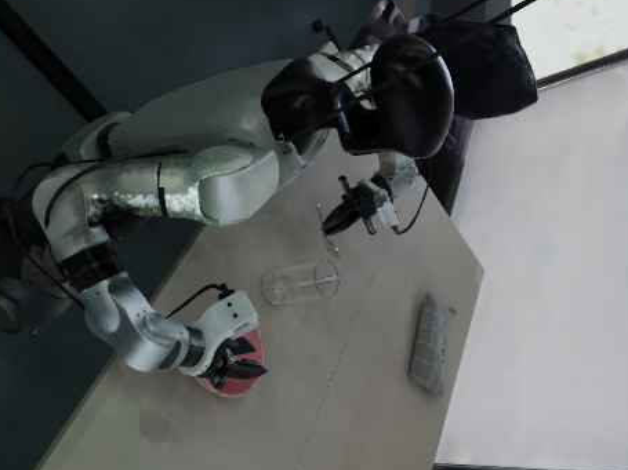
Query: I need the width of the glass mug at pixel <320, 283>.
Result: 0.06 metres
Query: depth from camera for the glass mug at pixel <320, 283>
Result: 1.14 metres
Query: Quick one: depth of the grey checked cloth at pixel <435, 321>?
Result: 1.49 metres
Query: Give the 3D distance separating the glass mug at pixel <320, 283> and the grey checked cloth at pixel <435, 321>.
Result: 0.46 metres
